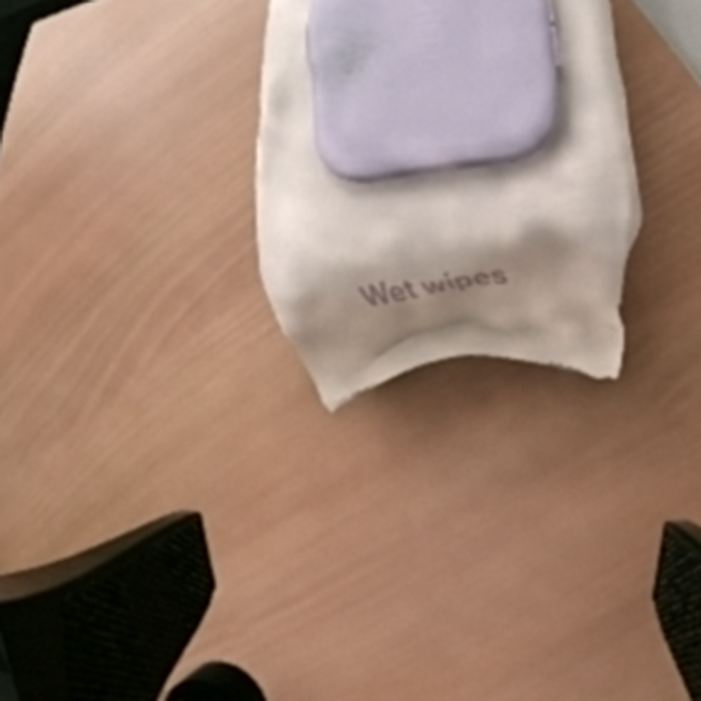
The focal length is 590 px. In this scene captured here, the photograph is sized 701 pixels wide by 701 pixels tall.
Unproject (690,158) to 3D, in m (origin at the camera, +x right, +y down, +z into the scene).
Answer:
(0.123, -0.078, 0.189)

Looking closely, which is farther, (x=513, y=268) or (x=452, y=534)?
(x=452, y=534)

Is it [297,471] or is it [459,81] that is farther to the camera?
[297,471]

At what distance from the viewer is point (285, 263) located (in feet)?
0.547

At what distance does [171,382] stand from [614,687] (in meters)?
0.225

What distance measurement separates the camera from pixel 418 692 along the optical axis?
20.3 centimetres

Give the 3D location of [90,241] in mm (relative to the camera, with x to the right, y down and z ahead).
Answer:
(-139, -60, 292)

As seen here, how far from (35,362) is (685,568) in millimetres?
320

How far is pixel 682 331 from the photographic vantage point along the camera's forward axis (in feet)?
0.602

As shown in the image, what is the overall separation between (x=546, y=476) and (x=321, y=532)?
0.091 metres

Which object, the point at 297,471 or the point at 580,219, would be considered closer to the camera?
the point at 580,219

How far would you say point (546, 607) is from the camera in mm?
189

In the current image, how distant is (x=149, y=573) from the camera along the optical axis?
0.344 ft

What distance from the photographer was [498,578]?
0.647 ft

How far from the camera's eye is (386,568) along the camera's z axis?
213 millimetres

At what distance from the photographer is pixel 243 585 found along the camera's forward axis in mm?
236

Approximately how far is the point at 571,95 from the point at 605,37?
0.025 metres
